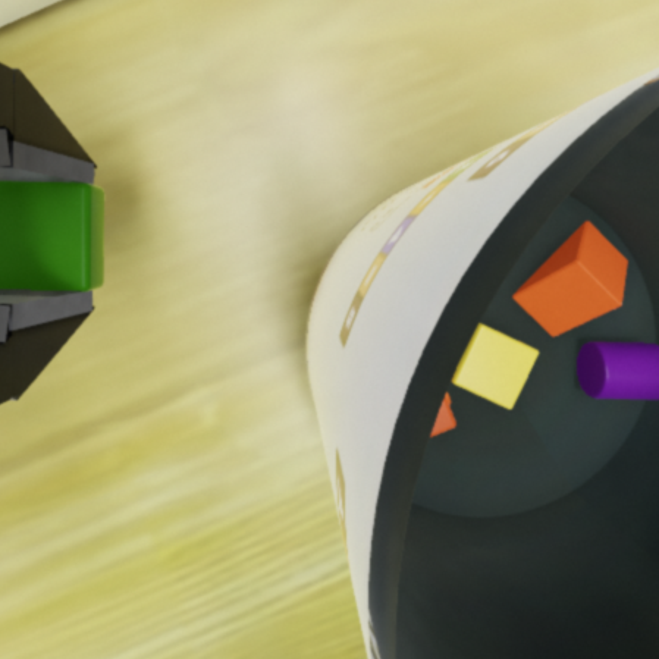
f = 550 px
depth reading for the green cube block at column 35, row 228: 146 millimeters
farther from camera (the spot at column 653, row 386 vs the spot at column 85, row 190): the spot at column 653, row 386
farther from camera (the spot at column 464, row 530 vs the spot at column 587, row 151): the spot at column 464, row 530
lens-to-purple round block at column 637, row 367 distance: 275 millimeters
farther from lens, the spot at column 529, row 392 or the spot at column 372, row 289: the spot at column 529, row 392
